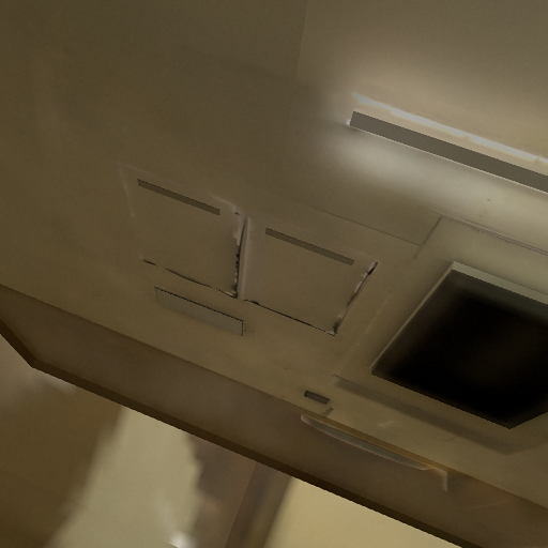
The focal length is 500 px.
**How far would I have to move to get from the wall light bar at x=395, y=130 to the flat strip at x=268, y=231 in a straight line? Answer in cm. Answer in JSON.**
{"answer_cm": 30.0}

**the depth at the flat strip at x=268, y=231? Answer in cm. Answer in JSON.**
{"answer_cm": 79.0}

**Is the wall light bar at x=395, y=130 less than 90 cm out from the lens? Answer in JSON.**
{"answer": true}

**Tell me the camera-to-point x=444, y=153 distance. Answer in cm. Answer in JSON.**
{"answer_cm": 54.1}

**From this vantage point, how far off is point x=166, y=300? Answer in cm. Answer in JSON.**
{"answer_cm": 116.3}

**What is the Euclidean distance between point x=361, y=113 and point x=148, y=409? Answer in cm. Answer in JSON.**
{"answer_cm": 199.0}

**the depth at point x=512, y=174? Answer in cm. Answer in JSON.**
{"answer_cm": 53.2}

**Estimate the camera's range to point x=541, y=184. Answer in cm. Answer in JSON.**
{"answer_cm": 52.9}

